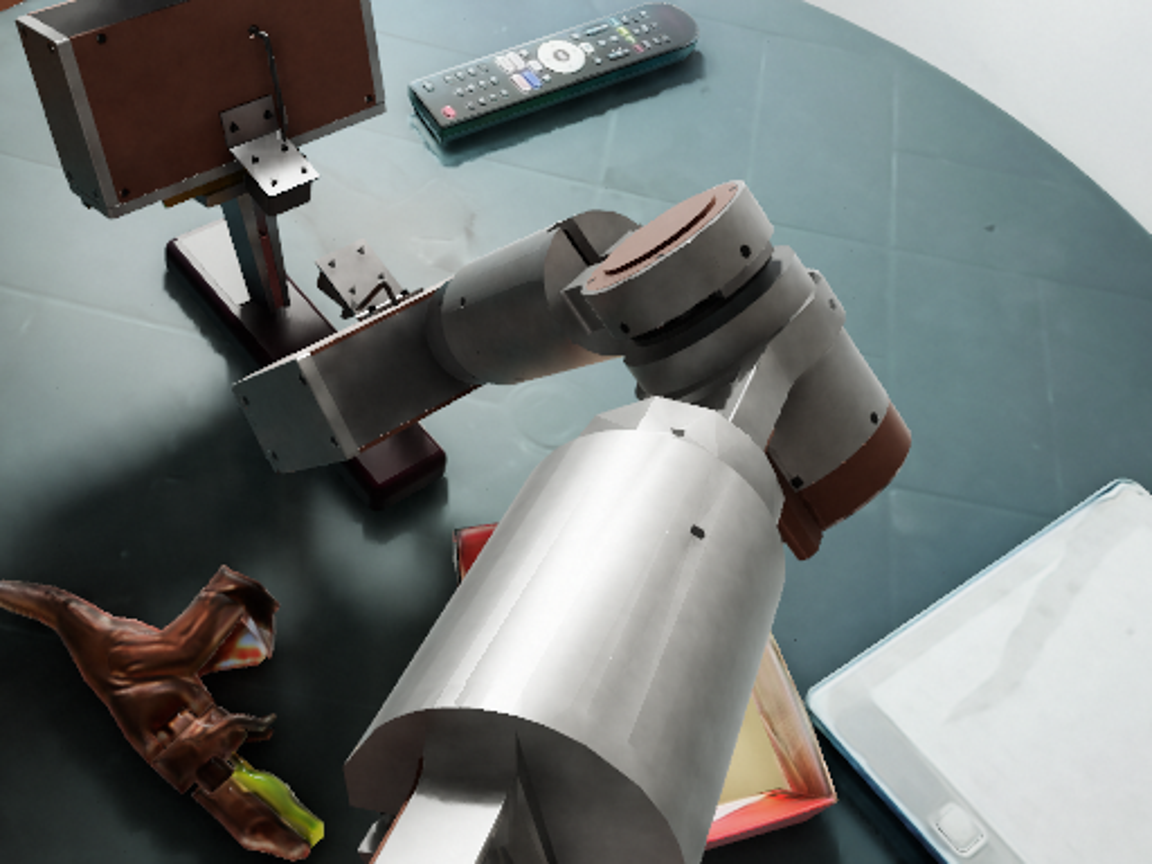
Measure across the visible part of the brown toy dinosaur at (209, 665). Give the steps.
True size ≈ 8.3 cm
Endpoints: (128, 742), (278, 601)
Size in pixels = √((278 − 128)² + (742 − 601)²) = 206 px
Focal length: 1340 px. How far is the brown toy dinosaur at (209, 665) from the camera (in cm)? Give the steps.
Depth = focal length × true size / size in pixels = 1340 × 8.3 / 206 = 54.0 cm
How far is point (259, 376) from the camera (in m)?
0.54
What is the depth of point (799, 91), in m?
0.93
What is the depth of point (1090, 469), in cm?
76.8
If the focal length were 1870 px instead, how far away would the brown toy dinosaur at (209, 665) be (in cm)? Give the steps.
Depth = focal length × true size / size in pixels = 1870 × 8.3 / 206 = 75.3 cm
